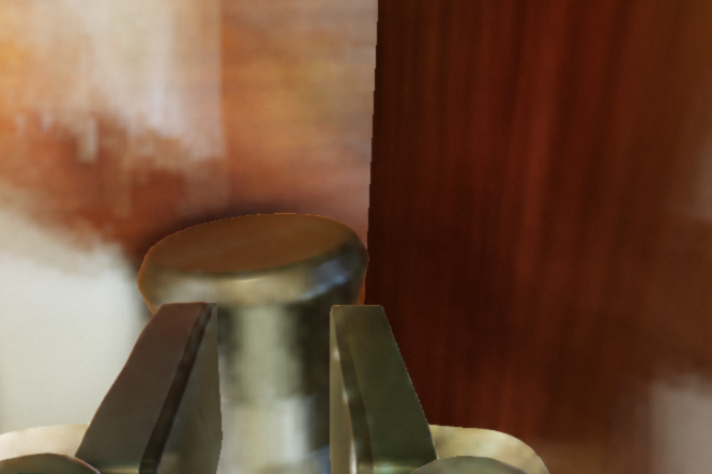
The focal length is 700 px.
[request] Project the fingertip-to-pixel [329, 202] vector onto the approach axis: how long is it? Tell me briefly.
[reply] 4.8 cm more.
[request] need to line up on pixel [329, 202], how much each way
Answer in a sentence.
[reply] Slide 0.9 cm right and 1.2 cm up.
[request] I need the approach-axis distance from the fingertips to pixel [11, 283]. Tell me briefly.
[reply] 2.4 cm along the approach axis.
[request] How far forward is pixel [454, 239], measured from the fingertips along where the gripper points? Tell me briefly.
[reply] Estimated 2.7 cm.
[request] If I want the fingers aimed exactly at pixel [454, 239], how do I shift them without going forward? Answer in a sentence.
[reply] You'd go 2.9 cm right and 1.1 cm up.
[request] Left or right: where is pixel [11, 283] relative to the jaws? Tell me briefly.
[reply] Left for pixel [11, 283].
